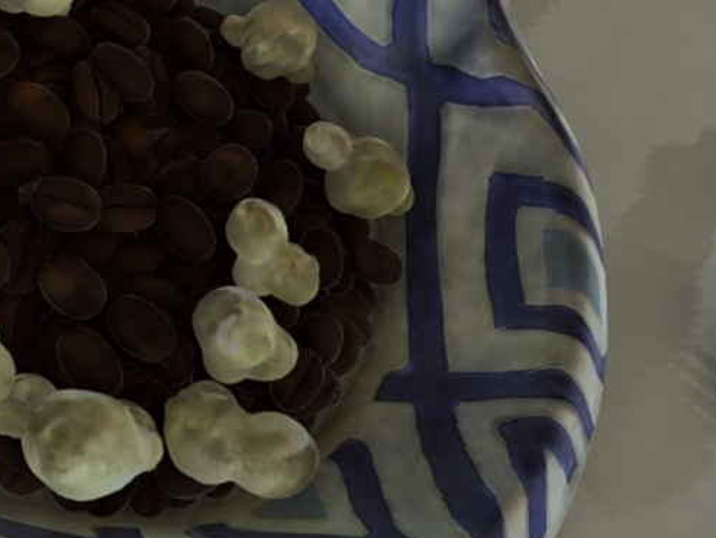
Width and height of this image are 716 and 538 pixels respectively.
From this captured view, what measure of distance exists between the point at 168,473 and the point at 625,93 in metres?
0.158

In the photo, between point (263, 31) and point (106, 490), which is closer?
point (106, 490)

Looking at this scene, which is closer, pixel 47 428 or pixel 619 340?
pixel 47 428

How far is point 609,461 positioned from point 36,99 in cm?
12.8

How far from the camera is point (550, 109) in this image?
159 mm

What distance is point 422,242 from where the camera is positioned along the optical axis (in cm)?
17.0

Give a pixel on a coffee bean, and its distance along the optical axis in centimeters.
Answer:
(73,293), 12.8 centimeters

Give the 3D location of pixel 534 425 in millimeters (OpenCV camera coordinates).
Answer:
(25, 23, 136)

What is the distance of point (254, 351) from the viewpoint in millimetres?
128

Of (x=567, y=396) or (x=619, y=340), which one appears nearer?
(x=567, y=396)

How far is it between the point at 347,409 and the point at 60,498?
51 millimetres

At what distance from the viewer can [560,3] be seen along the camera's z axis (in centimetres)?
23.6

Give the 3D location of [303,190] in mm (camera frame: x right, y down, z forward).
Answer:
(-10, -14, 165)

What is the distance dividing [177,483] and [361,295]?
0.049m

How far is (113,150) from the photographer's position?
0.484 feet

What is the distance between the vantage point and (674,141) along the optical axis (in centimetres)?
24.1

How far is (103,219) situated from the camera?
138 mm

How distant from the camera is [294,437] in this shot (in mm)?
126
